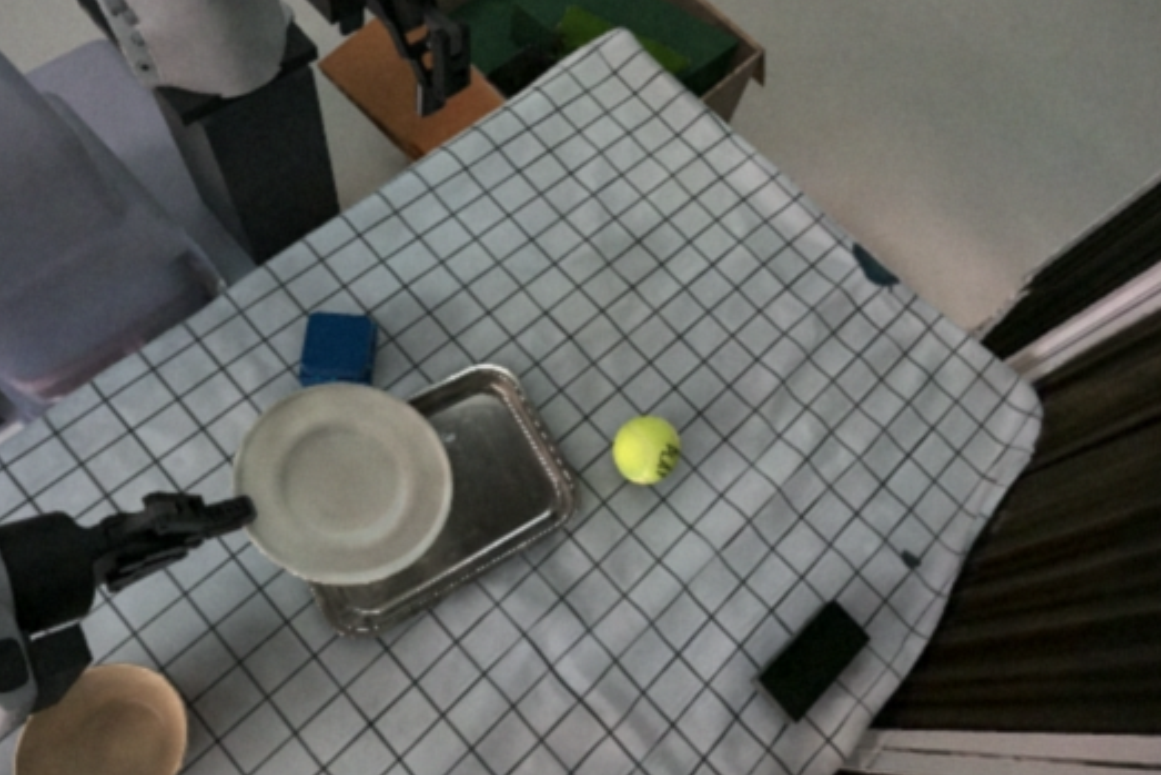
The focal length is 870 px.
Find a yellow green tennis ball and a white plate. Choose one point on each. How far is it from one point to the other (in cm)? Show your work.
Yellow green tennis ball: pixel (649, 438), depth ≈ 84.2 cm
White plate: pixel (387, 474), depth ≈ 77.0 cm
Offset in the image plane ≈ 23.5 cm
Depth offset = 84.2 − 77.0 = 7.2 cm
Straight-line distance = √(offset in the image plane² + depth offset²) = √(23.5² + 7.2²) = 24.6 cm
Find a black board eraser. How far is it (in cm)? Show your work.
Pixel: (811, 678)
Edges: (769, 705), (852, 618)
Span in pixels = √((852 − 769)² + (705 − 618)²) = 120 px
Physical span ≈ 11.6 cm
Depth = focal length × physical span / span in pixels = 870 × 11.6 / 120 = 84.1 cm
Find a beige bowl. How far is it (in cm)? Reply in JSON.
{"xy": [145, 740], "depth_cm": 70.8}
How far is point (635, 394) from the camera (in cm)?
92.3
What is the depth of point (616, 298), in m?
0.96
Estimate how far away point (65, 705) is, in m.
0.69
